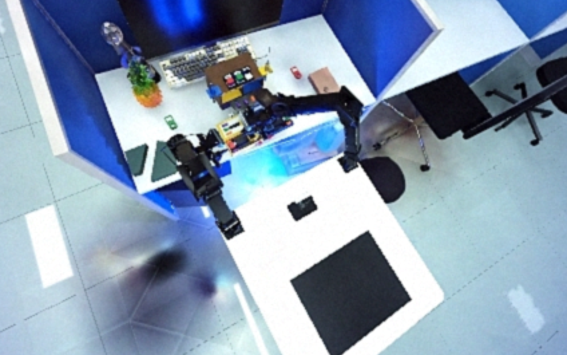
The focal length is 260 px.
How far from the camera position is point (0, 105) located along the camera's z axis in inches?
70.42

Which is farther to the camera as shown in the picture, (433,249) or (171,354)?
(433,249)

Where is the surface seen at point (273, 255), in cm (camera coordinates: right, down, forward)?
(-4.0, 31.4, 106.0)

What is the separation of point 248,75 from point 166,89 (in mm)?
392

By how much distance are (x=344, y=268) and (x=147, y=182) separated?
875mm

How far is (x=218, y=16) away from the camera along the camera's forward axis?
100.7 centimetres

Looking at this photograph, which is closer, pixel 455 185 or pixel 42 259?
pixel 42 259

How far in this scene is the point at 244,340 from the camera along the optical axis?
5.294 ft

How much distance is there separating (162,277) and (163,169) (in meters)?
0.915

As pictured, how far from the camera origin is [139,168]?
3.417ft

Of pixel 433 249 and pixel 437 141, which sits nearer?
pixel 433 249

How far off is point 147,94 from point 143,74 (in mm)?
85

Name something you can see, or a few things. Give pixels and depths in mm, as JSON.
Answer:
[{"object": "black rack", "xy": [248, 68], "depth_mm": 1125}, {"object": "black rectangular slab", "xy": [343, 288], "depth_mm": 1044}, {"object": "shelf", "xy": [210, 74], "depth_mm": 1116}]

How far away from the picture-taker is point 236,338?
161.1 cm

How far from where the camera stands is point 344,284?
1049mm

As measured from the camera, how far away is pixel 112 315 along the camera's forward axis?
5.071 ft

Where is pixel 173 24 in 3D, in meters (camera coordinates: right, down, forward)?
(-0.400, -0.553, 0.941)

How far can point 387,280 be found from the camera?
1080mm
